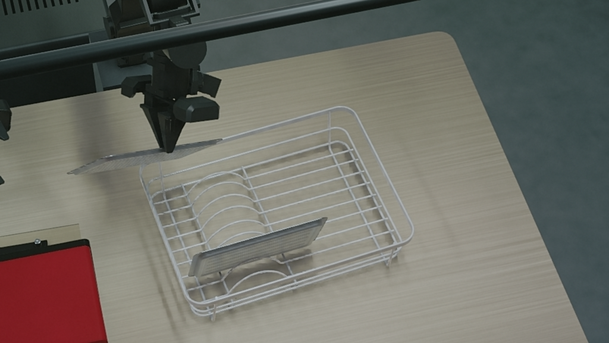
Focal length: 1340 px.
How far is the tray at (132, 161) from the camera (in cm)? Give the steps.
Physical size ≈ 22.4 cm
Edges: (77, 168), (211, 146)
Apparent size = sqrt((211 - 77)^2 + (168 - 146)^2) = 136 px
Depth = focal length * physical size / apparent size = 1340 * 22.4 / 136 = 220.7 cm
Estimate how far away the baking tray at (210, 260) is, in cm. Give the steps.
Physical size ≈ 22.0 cm
Edges: (189, 267), (321, 230)
Apparent size = sqrt((321 - 189)^2 + (267 - 230)^2) = 137 px
Depth = focal length * physical size / apparent size = 1340 * 22.0 / 137 = 215.2 cm
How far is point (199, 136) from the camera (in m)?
2.430
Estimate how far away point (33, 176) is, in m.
2.364
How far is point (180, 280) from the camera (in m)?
2.130
